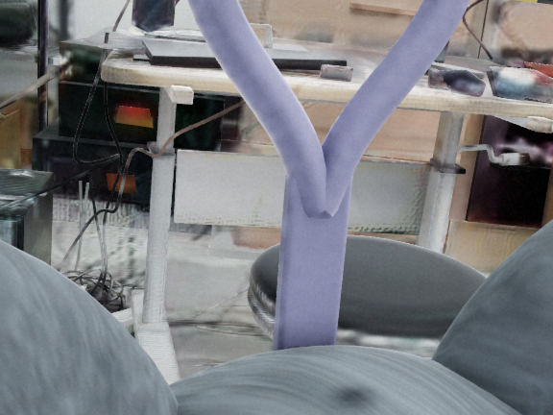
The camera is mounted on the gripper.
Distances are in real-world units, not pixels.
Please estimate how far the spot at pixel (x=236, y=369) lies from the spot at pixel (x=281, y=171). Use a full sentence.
A string stretched from the spot at pixel (x=236, y=369) to the spot at pixel (x=281, y=171) would measure 164.9 cm.
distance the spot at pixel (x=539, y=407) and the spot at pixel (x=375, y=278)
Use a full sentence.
Between the spot at pixel (x=539, y=407) and the spot at pixel (x=375, y=278), the distance is 94.1 cm.
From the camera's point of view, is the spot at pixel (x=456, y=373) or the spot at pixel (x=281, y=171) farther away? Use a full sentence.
Ranking the spot at pixel (x=281, y=171) and the spot at pixel (x=456, y=373) by depth, the farther comes out as the spot at pixel (x=281, y=171).
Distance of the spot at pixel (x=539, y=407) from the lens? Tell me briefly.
The depth of the spot at pixel (x=539, y=407) is 7.4 cm.
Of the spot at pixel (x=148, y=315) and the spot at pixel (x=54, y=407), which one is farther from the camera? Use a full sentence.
Between the spot at pixel (x=54, y=407) and the spot at pixel (x=148, y=315), the object deeper in the scene is the spot at pixel (x=148, y=315).
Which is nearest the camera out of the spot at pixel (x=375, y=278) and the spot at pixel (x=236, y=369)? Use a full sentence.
For the spot at pixel (x=375, y=278) versus the spot at pixel (x=236, y=369), closer to the camera is the spot at pixel (x=236, y=369).
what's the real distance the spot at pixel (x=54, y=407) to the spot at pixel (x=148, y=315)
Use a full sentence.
The segment joining the spot at pixel (x=54, y=407) and the spot at pixel (x=148, y=315) has a length of 166.2 cm.
